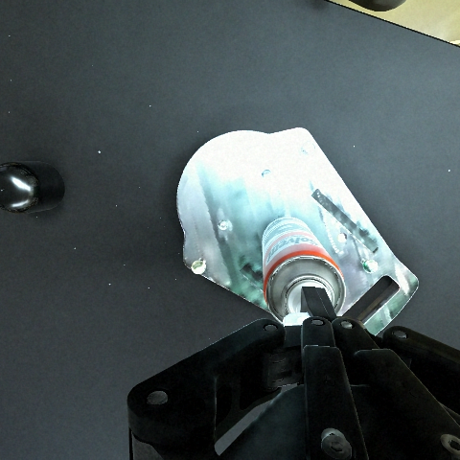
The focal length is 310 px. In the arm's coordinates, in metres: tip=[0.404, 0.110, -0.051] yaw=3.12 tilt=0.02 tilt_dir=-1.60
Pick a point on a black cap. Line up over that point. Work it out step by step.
Black cap: pixel (26, 196)
Going straight down, the gripper lands at: (310, 299)
Gap right in the picture ≈ -0.252 m
Gap up in the picture ≈ 0.030 m
Picture right, in the arm's axes = (cos(yaw), sin(yaw)) = (cos(3.12), sin(3.12)) = (-1.000, 0.022)
Picture up, in the arm's axes = (-sin(yaw), cos(yaw)) = (-0.022, -1.000)
Move = gap right × picture right + gap up × picture up = -0.252 × (-1.000, 0.022) + 0.030 × (-0.022, -1.000) = (0.251, -0.036) m
Goal = tip + move = (0.404, 0.110) + (0.251, -0.036) = (0.655, 0.074) m
Length of the move = √(0.251² + (-0.036)²) = 0.254 m
Already lined up (within 0.02 m)? 0.254 ≥ 0.02, so no
